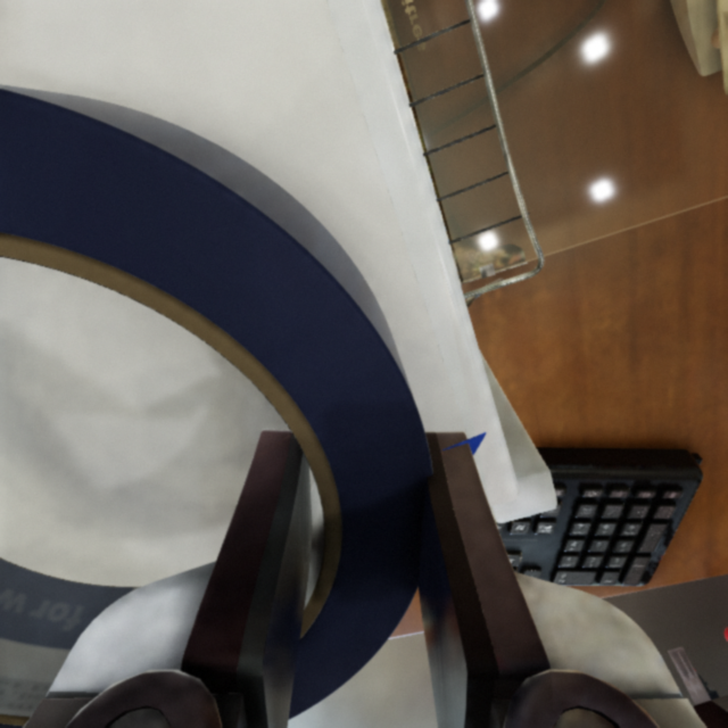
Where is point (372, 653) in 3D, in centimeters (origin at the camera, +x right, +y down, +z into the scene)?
(0.1, 4.7, 7.8)

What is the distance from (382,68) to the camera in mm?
87

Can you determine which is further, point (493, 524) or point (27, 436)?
point (27, 436)

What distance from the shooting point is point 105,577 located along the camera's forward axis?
14.1 cm

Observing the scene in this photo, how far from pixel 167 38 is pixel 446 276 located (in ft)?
0.220

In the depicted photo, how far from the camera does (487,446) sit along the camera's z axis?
12.0cm

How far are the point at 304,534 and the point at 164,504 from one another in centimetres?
7.9

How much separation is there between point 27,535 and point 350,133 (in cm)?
13.5

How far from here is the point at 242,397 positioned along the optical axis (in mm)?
116

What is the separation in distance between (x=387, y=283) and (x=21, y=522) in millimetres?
119

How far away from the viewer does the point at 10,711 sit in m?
0.079

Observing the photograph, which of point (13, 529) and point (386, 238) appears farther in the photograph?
point (13, 529)

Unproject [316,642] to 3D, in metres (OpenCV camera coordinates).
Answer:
(-0.007, 0.043, 0.076)

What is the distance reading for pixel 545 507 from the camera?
133 millimetres

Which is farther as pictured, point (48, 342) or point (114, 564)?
point (114, 564)

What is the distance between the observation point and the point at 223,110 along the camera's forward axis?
0.297ft

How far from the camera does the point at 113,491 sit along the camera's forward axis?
128 millimetres

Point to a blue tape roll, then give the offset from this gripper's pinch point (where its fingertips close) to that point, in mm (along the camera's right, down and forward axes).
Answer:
(170, 245), offset (-19, -30, -30)
